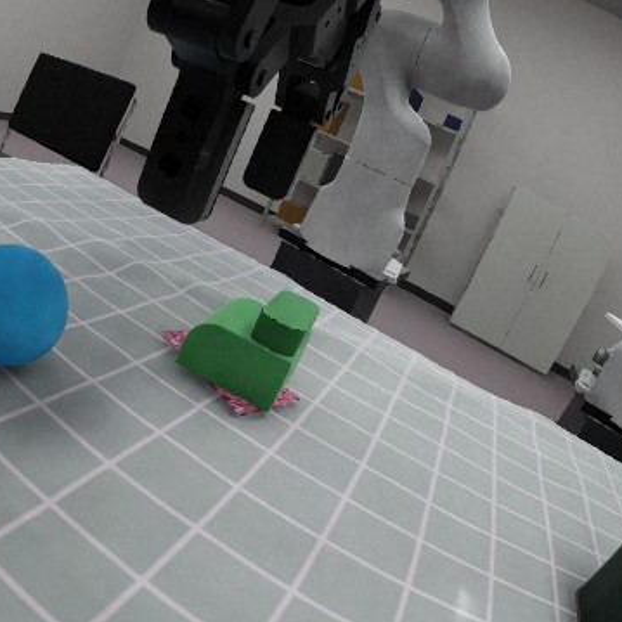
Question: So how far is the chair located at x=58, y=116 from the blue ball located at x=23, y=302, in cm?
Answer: Between the chair located at x=58, y=116 and the blue ball located at x=23, y=302, the distance is 137.8 cm.

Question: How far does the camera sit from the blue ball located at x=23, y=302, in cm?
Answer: Seen from the camera, the blue ball located at x=23, y=302 lies at a depth of 19.2 cm.

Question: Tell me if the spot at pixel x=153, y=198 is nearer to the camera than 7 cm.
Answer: No

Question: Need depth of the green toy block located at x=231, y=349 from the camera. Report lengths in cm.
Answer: The camera sees the green toy block located at x=231, y=349 at a depth of 28.2 cm.

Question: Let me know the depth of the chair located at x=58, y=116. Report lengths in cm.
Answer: From the look of it, the chair located at x=58, y=116 is 127.5 cm from the camera.

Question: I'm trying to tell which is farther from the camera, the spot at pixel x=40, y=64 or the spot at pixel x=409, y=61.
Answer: Of the spot at pixel x=40, y=64 and the spot at pixel x=409, y=61, the one with the larger depth is the spot at pixel x=40, y=64.

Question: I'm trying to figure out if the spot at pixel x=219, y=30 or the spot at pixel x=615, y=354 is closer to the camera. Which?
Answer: The nearer to the camera, of the spot at pixel x=219, y=30 and the spot at pixel x=615, y=354, is the spot at pixel x=219, y=30.

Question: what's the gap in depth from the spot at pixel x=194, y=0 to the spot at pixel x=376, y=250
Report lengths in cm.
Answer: Compared with the spot at pixel x=194, y=0, the spot at pixel x=376, y=250 is farther from the lens by 61.2 cm.

